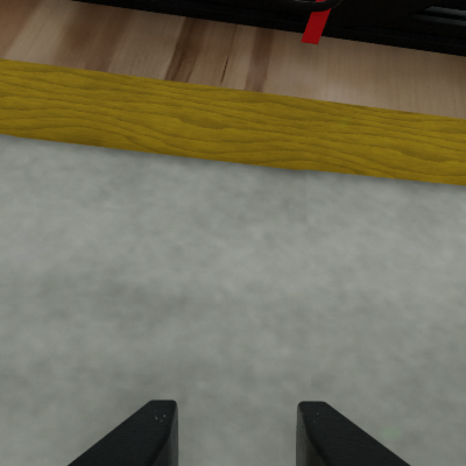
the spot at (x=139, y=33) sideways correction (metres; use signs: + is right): -0.054
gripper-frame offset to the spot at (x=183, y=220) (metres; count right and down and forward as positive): [-0.012, -0.013, 0.075]
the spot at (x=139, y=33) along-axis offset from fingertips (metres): 0.373
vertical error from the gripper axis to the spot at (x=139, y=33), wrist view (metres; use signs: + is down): -0.047
